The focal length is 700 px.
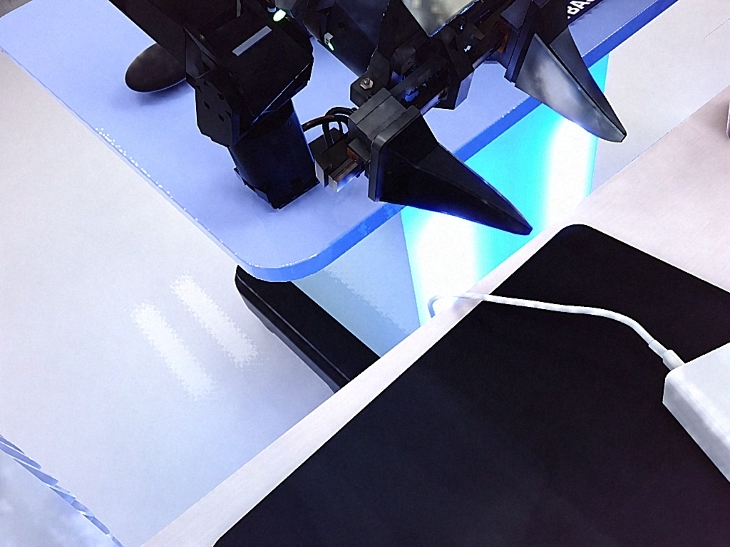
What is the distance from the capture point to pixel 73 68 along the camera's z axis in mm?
841

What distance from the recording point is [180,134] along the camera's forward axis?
26.80 inches

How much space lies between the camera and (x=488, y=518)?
352 mm

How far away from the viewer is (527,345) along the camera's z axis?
1.365 feet

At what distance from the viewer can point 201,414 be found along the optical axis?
1.396 m

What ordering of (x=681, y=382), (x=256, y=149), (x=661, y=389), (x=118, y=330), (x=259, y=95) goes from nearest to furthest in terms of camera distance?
(x=681, y=382) < (x=661, y=389) < (x=259, y=95) < (x=256, y=149) < (x=118, y=330)

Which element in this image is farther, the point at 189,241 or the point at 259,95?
the point at 189,241

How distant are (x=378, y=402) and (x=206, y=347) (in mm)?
1158

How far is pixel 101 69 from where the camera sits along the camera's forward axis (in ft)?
2.692

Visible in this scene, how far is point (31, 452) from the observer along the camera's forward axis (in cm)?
143.3

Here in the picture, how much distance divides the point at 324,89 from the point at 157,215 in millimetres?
1314

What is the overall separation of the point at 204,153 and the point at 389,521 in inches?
15.91

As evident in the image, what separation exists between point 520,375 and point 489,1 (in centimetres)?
44.6

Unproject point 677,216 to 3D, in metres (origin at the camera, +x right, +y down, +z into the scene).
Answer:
(0.204, -0.037, 0.459)

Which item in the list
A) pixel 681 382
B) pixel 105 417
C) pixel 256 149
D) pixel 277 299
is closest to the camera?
pixel 681 382

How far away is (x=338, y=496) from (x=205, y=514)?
7.8 cm

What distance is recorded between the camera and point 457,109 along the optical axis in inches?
23.67

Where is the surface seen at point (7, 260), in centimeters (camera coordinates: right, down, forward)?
(-96.7, -3.6, 190.7)

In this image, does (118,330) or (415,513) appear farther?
(118,330)

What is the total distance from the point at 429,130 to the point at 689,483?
0.690 feet

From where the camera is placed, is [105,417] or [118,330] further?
[118,330]

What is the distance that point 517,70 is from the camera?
378 millimetres

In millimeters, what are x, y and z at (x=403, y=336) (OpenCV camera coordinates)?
(56, 92, 1025)
